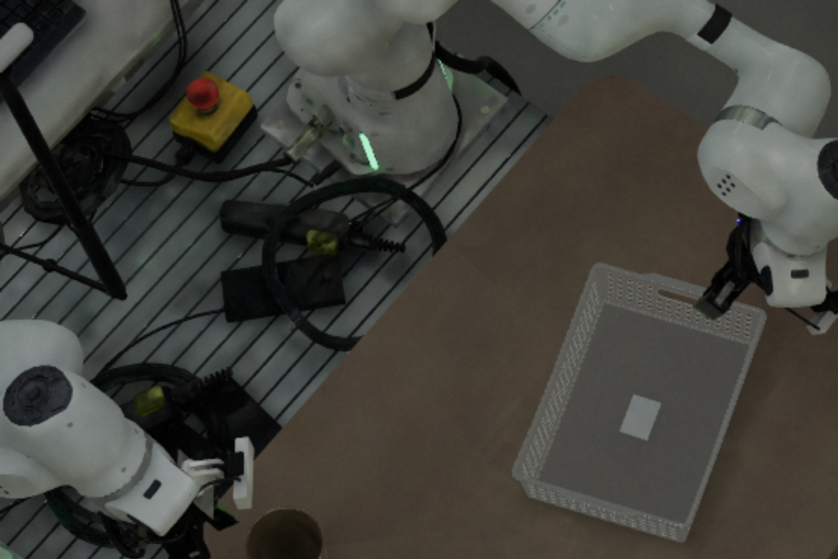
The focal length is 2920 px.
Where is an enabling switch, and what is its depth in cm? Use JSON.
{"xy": [153, 406], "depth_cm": 350.3}
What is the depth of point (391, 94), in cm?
350.9
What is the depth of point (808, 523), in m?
3.32
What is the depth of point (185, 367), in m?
3.60
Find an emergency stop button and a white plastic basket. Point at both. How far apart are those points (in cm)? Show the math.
Emergency stop button: at (211, 115), depth ≈ 367.3 cm
White plastic basket: at (669, 394), depth ≈ 339.2 cm
Difference across the image ≈ 66.4 cm
Depth difference = 367.3 − 339.2 = 28.1 cm
Distance = √(difference across the image² + depth difference²) = √(66.4² + 28.1²) = 72.1 cm
